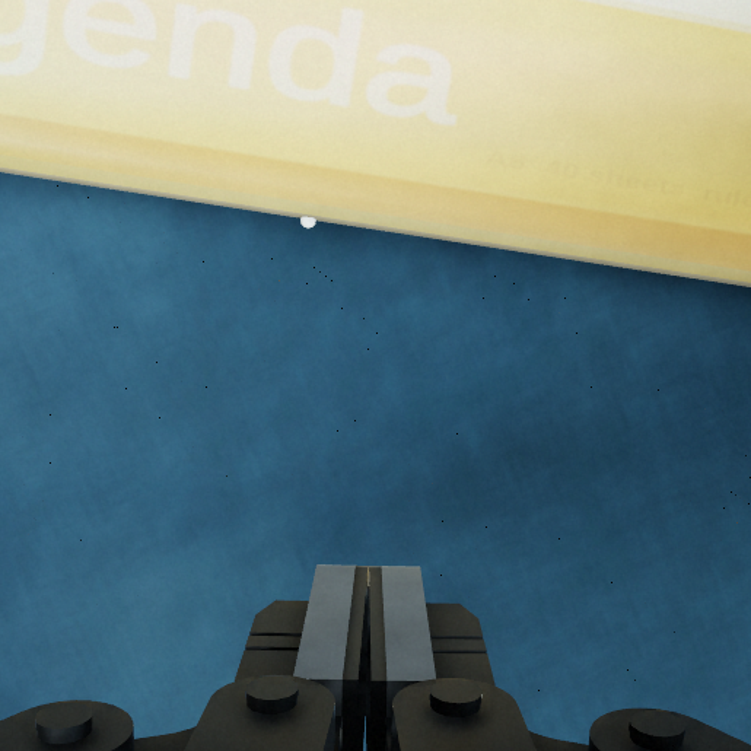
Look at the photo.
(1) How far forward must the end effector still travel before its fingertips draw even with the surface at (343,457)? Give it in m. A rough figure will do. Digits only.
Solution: 0.09
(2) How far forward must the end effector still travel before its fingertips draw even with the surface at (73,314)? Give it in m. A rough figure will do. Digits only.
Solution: 0.09
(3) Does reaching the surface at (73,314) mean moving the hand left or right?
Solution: left
